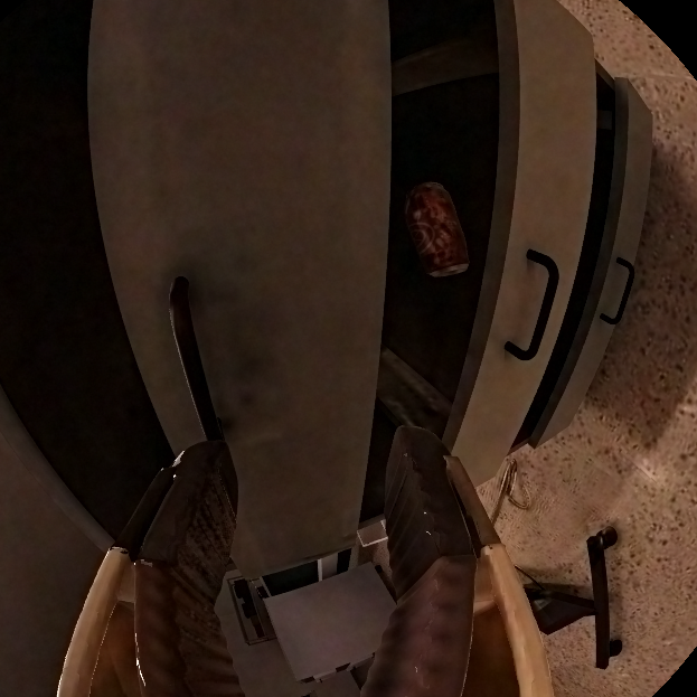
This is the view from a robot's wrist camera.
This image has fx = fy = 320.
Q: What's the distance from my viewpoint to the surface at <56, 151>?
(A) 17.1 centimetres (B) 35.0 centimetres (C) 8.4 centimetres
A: A
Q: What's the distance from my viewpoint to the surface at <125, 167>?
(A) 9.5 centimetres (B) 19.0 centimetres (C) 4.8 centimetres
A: A
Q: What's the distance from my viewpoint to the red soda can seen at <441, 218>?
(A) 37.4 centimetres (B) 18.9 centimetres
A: A
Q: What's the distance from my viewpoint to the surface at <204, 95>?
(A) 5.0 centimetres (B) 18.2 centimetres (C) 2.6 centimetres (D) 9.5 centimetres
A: D
